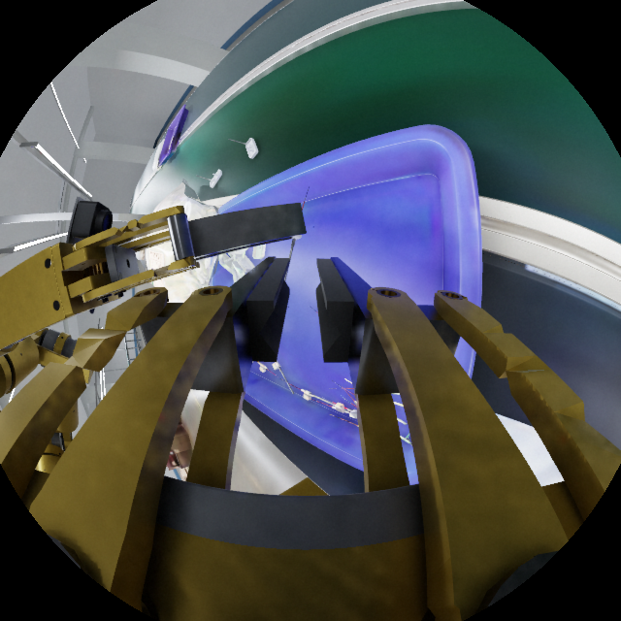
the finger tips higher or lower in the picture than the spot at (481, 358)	higher
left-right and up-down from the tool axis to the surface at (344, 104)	0.047 m to the right / 0.178 m up
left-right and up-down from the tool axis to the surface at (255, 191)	0.056 m to the left / 0.065 m up
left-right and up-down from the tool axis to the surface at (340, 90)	0.044 m to the right / 0.207 m up
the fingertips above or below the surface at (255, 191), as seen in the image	below
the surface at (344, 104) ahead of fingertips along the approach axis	0.155 m
